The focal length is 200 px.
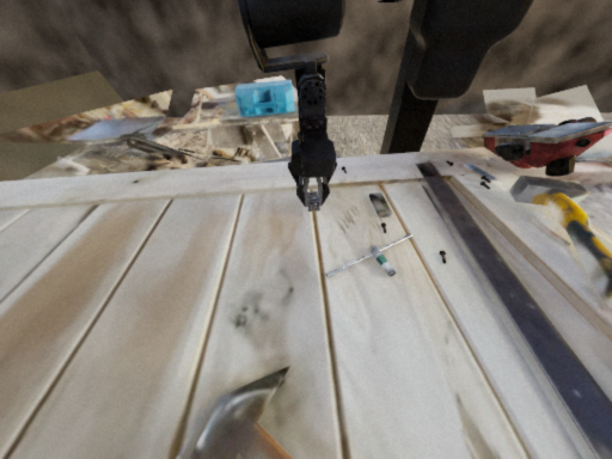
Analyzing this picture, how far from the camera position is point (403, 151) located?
1.006 m

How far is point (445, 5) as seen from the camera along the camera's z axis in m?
0.518

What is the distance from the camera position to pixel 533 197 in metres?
0.446

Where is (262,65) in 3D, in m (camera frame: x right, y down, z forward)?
(-0.056, -0.212, 0.263)

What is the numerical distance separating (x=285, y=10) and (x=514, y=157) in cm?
58.3

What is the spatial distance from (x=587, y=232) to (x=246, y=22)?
0.615 m

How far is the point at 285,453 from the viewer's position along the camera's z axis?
0.677 feet

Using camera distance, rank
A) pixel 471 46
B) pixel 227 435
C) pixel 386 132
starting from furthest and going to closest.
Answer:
1. pixel 386 132
2. pixel 471 46
3. pixel 227 435

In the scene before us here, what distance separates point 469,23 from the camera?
0.537 m

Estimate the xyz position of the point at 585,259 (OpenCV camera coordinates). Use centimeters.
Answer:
(45.5, 5.0, 33.3)

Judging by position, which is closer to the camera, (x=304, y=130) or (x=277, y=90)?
(x=304, y=130)

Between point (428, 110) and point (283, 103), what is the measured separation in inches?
43.11

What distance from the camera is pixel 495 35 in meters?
0.554

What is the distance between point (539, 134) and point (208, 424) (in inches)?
30.78

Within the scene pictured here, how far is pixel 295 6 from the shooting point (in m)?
0.226

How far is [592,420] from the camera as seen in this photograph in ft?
0.716

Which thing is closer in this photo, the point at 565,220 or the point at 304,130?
the point at 304,130
